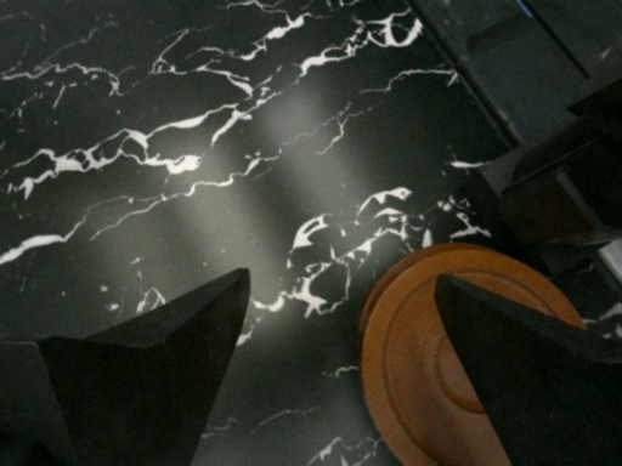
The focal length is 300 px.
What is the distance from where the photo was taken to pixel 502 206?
0.147 metres

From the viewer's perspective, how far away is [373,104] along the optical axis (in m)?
0.191

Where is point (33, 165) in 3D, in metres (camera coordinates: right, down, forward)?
(-0.172, -0.042, 0.183)

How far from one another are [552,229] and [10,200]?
29.0 cm

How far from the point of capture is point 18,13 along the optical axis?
20.6 centimetres

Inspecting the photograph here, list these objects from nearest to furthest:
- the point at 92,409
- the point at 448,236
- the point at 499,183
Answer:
the point at 92,409, the point at 499,183, the point at 448,236

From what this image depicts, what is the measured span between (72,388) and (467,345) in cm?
9.1

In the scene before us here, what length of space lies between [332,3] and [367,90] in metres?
0.073

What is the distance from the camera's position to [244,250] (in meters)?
0.173

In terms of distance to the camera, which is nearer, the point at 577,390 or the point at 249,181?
the point at 577,390

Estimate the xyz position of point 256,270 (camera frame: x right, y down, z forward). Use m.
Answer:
(-0.031, 0.021, 0.171)

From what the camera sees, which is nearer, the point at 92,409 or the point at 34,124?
the point at 92,409

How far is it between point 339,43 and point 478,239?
0.157 meters

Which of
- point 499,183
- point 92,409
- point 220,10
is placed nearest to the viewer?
point 92,409

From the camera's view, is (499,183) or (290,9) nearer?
(499,183)

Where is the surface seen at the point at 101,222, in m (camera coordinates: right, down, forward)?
(-0.125, -0.006, 0.176)

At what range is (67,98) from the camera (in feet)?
0.632

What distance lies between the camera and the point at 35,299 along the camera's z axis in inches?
6.59

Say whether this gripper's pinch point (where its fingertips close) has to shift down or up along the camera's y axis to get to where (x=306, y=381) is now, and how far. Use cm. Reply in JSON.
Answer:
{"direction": "down", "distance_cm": 6.1}

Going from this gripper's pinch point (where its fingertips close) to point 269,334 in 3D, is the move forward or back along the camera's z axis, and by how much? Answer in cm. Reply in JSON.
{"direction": "forward", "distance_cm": 5.5}

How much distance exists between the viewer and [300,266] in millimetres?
171

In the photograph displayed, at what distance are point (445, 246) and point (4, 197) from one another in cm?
26.1

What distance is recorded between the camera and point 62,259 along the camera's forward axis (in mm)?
172

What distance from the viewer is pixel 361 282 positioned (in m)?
0.169

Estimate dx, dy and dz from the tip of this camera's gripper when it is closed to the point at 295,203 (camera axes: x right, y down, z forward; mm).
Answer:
(-21, -37, 70)

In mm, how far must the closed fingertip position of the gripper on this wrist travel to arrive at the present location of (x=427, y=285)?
59

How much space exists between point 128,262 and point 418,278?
0.527ft
